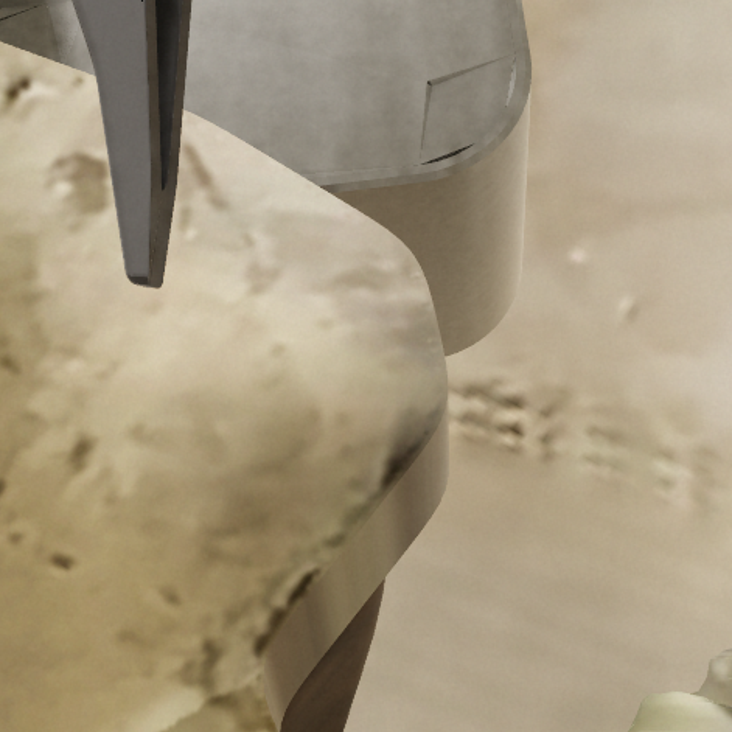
Find the distance between the point at x=328, y=66 and the camera. Use a full sentence. The estimated depth of the point at x=328, y=66 from the camera is 0.982m.
Not the pixel distance, the real one: how far is the point at x=505, y=156 from the point at x=440, y=42? Use a full sentence. Between the point at x=505, y=156 and the point at x=440, y=42, the distance is 0.052m.
Depth of the point at x=440, y=42 from the viewer? Use a full sentence. From the viewpoint of this photo, the point at x=440, y=42 is 0.984m away.
Distance between the point at x=398, y=25 and the point at x=445, y=191 please
Use a full sentence. The distance separating the point at x=398, y=25 and the point at x=445, y=191 is roughly 0.070m.
